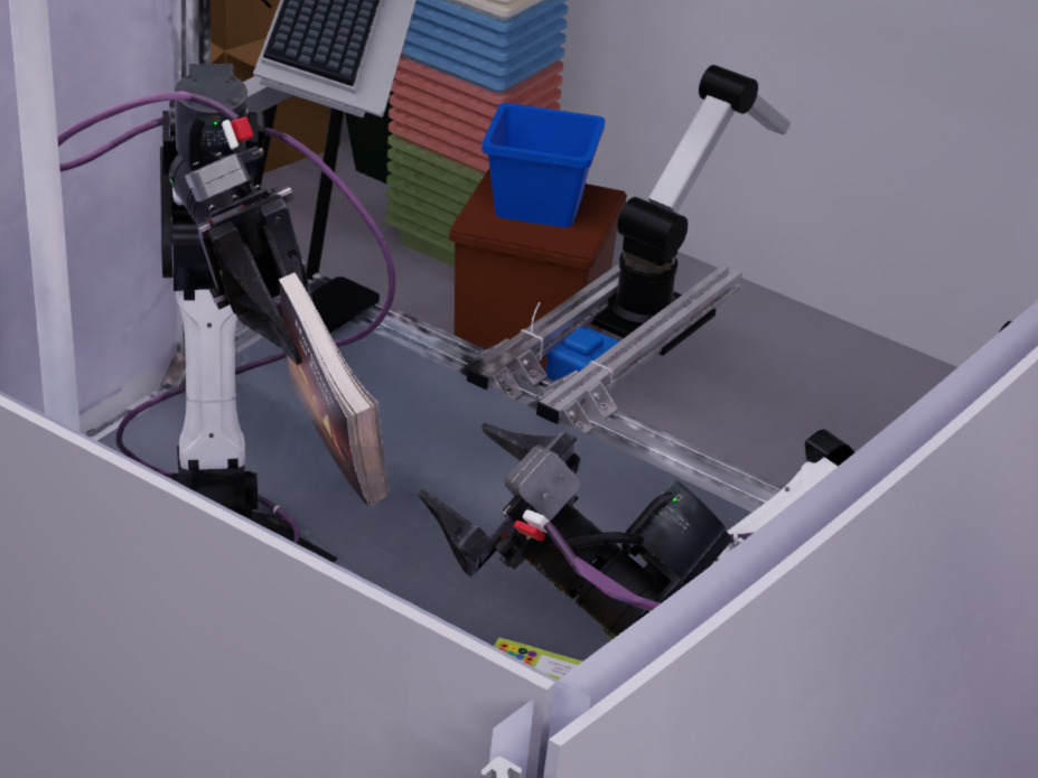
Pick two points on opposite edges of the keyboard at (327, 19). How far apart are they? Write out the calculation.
True size ≈ 10.3 cm
Endpoints: (282, 5), (368, 32)
Apparent size = √((368 − 282)² + (32 − 5)²) = 90 px
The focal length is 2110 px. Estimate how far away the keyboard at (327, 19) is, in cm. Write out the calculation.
Distance = focal length × true size ÷ apparent size = 2110 × 10.3 ÷ 90 = 241.5 cm
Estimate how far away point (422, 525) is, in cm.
230.9
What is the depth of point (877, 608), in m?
0.898
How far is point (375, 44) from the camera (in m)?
2.423
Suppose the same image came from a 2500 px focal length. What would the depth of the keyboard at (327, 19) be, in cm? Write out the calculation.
Distance = focal length × true size ÷ apparent size = 2500 × 10.3 ÷ 90 = 286.1 cm
